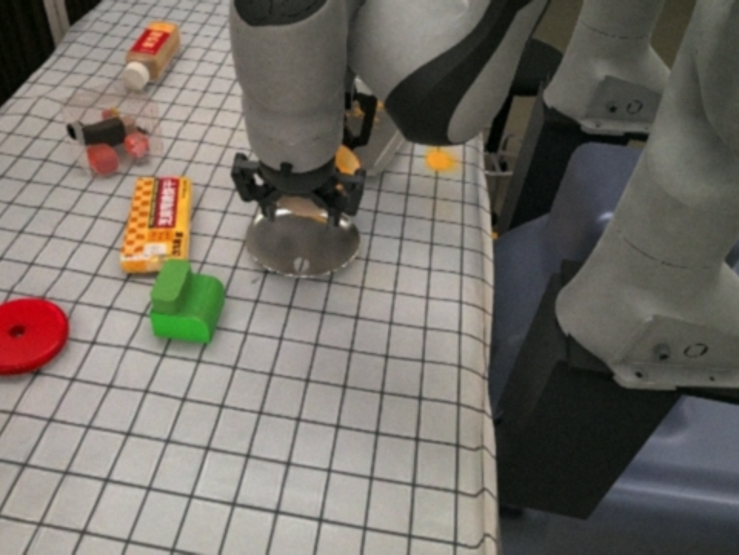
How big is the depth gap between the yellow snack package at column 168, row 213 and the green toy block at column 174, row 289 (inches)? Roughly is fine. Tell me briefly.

Estimated 5 inches.

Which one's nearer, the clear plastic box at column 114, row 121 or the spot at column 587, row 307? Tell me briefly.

The nearer one is the spot at column 587, row 307.

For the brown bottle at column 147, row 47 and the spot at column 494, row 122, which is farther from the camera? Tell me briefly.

The spot at column 494, row 122 is the farther one.

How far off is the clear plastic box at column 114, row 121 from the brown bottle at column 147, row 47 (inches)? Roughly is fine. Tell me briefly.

Somewhere around 11 inches.

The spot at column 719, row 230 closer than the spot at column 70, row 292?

Yes.

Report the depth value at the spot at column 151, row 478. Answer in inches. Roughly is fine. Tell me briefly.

I'd say 22 inches.

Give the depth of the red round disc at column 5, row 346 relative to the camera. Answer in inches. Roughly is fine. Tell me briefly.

Estimated at 25 inches.

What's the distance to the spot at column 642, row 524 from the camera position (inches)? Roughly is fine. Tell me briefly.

The camera is 39 inches from the spot at column 642, row 524.

